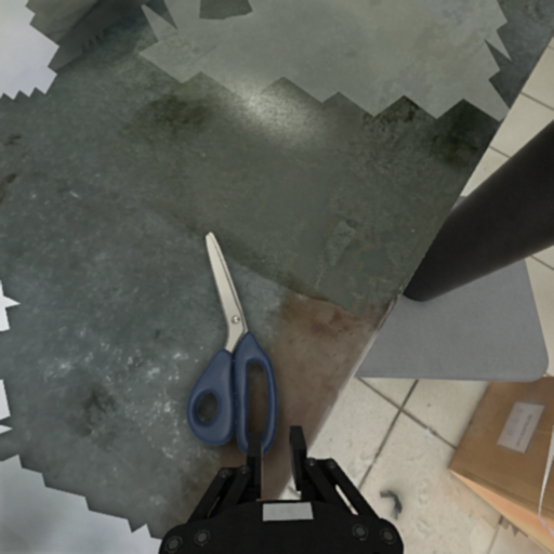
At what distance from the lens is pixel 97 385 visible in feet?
0.752

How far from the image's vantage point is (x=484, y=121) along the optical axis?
1.058 feet

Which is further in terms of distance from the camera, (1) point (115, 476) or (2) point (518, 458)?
(2) point (518, 458)

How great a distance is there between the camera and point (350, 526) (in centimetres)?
11.7

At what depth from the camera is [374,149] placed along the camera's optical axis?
1.005ft

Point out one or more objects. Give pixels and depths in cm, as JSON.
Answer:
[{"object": "grey-green jagged sheet", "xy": [414, 61], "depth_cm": 34.2}, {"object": "small dark clip", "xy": [399, 505], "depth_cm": 78.5}, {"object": "blue handled scissors", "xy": [218, 381], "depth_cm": 22.1}]

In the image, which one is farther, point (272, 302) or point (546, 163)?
point (546, 163)

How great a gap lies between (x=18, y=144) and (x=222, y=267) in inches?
9.53

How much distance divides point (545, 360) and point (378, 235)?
0.694 m

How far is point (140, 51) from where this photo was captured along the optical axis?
0.337 m

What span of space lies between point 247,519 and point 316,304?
16.0 cm

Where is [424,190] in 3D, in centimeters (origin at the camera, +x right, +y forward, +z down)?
(14.4, 29.3, -8.4)

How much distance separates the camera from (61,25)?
31.7 cm

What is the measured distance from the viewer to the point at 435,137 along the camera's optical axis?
0.314m

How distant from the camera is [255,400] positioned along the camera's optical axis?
0.754ft

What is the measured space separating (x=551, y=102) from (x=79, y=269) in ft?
5.933

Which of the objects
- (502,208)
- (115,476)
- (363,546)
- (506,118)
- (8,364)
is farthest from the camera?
(506,118)

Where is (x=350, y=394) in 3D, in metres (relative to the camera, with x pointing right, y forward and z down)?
(0.213, 0.877, 0.343)
